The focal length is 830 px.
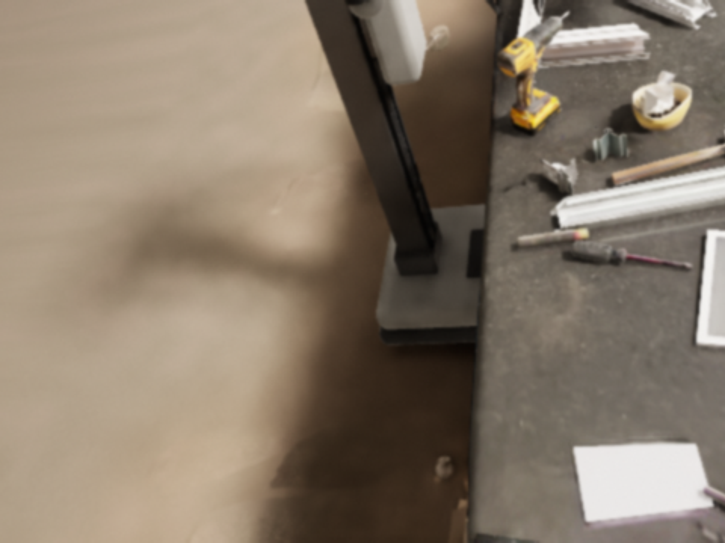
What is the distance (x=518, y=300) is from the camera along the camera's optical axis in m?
1.57

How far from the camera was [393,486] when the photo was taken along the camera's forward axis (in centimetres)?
239.8

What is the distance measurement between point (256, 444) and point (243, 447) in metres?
0.04

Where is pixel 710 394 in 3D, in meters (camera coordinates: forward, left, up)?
(1.343, -0.569, -0.201)

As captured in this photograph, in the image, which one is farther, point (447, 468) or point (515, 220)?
point (447, 468)

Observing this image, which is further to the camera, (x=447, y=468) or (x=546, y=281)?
(x=447, y=468)

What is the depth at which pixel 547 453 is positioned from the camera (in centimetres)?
136.2

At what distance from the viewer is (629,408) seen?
4.495 feet

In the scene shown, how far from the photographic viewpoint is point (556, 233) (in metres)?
1.62

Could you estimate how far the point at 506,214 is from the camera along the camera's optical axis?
171.9 centimetres

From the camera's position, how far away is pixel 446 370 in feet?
8.55

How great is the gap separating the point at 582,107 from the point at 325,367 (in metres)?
1.28

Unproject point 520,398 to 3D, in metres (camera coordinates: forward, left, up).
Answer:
(1.439, -0.274, -0.222)

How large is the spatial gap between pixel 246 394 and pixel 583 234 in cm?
149.9

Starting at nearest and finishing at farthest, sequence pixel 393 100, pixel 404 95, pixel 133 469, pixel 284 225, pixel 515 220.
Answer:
pixel 515 220
pixel 393 100
pixel 133 469
pixel 284 225
pixel 404 95

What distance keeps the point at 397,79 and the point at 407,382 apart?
3.305ft

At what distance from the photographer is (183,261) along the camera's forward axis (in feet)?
10.78
